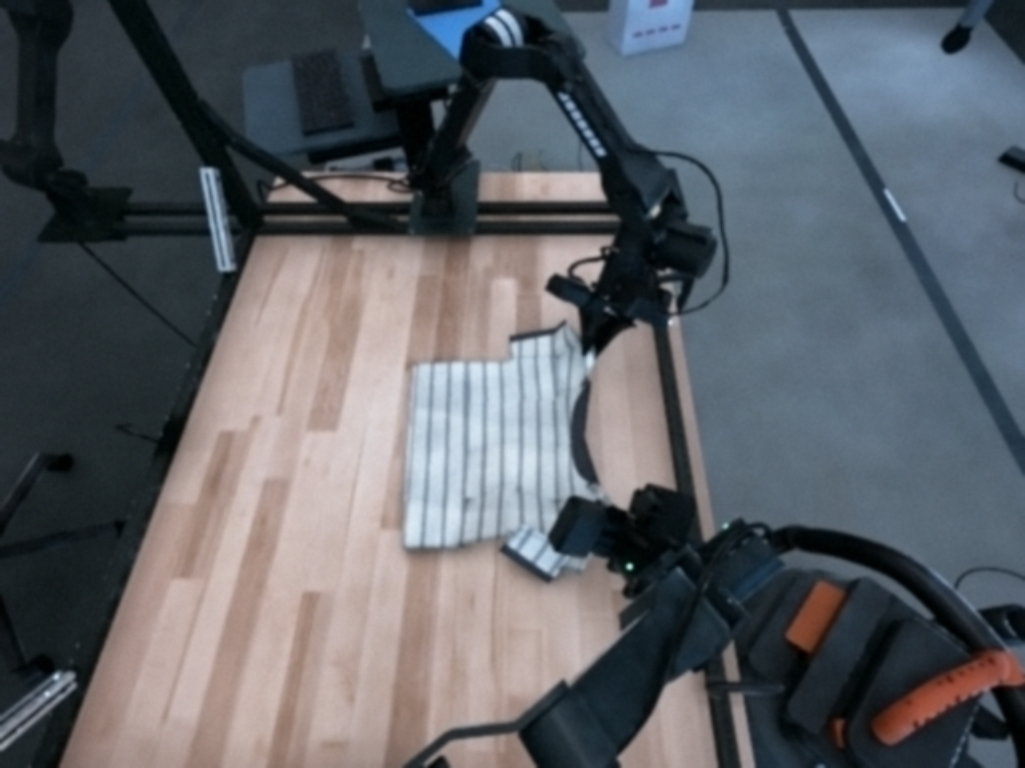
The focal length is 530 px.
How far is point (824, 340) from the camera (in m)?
1.771
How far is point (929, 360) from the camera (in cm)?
172.2
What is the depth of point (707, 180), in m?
2.195
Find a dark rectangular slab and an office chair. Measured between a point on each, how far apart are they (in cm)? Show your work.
Dark rectangular slab: pixel (325, 82), depth ≈ 152.8 cm
Office chair: pixel (40, 672), depth ≈ 126.2 cm
Offset across the image ≈ 166.9 cm
Depth offset = 152.8 - 126.2 = 26.6 cm
Total distance = √(offset across the image² + depth offset²) = √(166.9² + 26.6²) = 169.0 cm
